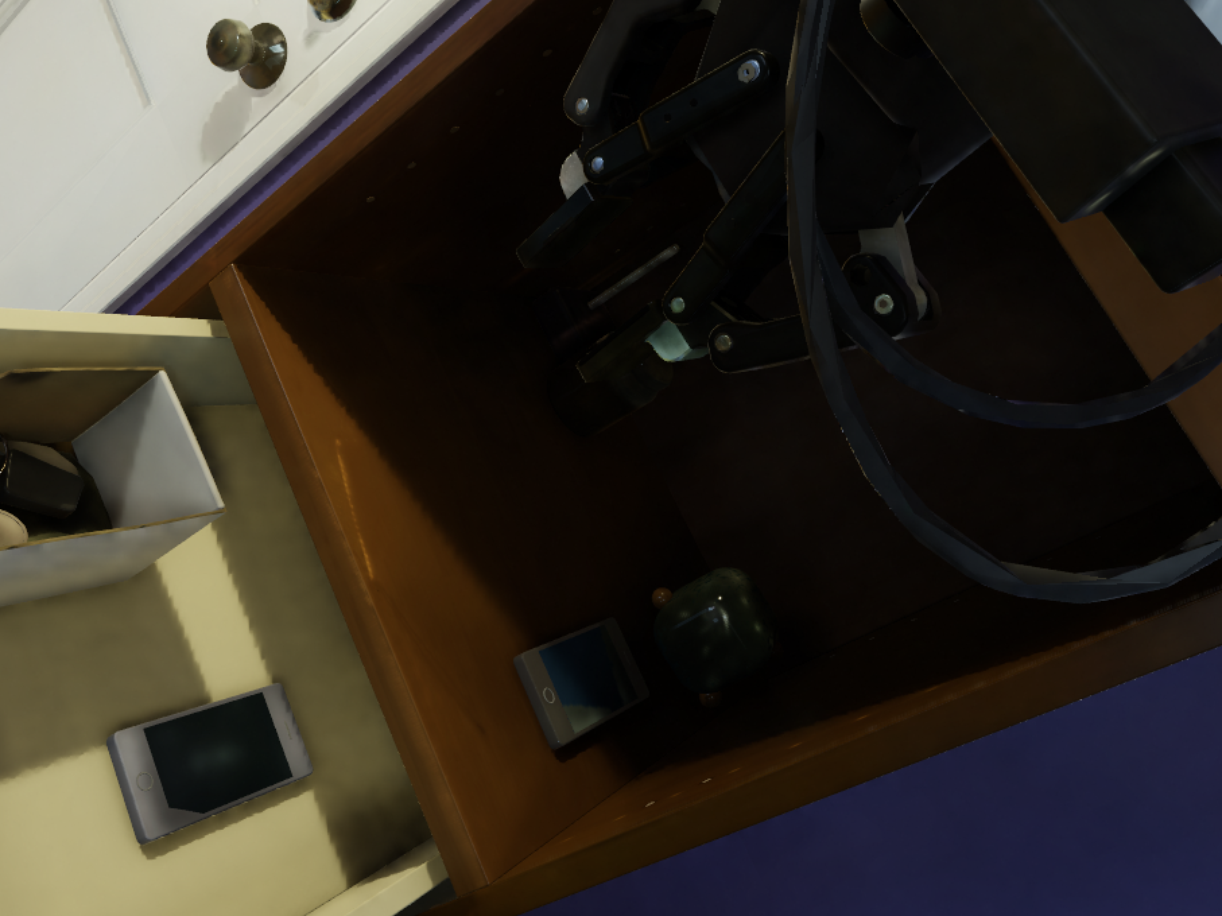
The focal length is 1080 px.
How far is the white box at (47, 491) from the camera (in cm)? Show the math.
Real size ~ 10.9 cm
Opposite edges: (46, 367), (48, 596)
Apparent size = sqrt((48 - 46)**2 + (596 - 367)**2) = 229 px
Depth = focal length * real size / apparent size = 1080 * 10.9 / 229 = 51.4 cm
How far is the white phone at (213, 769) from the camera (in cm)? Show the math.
Real size ~ 5.2 cm
Opposite edges: (193, 708), (227, 810)
Apparent size = sqrt((227 - 193)**2 + (810 - 708)**2) = 108 px
Depth = focal length * real size / apparent size = 1080 * 5.2 / 108 = 52.0 cm
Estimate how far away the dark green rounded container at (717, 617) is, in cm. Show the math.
Real size ~ 7.6 cm
Opposite edges: (667, 660), (763, 596)
Apparent size = sqrt((763 - 667)**2 + (660 - 596)**2) = 115 px
Depth = focal length * real size / apparent size = 1080 * 7.6 / 115 = 71.4 cm
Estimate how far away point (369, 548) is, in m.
0.545
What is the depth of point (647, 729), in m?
0.654
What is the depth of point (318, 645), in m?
0.645
